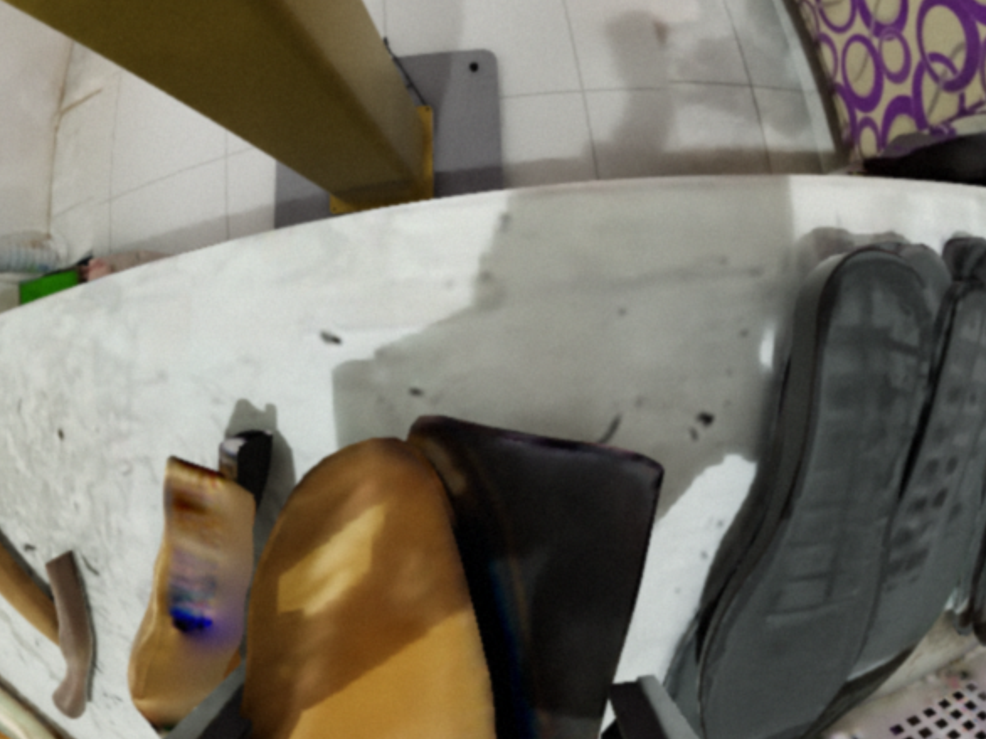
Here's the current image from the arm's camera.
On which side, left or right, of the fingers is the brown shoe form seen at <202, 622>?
It's left for the brown shoe form seen at <202, 622>.
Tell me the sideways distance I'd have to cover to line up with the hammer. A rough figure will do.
About 10 in left.
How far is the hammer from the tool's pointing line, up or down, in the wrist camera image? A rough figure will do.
It's 3 in down.
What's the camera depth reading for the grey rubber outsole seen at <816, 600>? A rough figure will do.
The camera is 5 in from the grey rubber outsole seen at <816, 600>.
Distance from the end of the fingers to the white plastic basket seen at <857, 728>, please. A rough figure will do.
roughly 10 in
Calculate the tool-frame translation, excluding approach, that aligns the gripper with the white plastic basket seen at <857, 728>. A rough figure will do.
The alignment correction needed for the white plastic basket seen at <857, 728> in the tool frame is 9 in right and 5 in down.
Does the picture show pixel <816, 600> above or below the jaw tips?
In the picture, pixel <816, 600> is above the jaw tips.
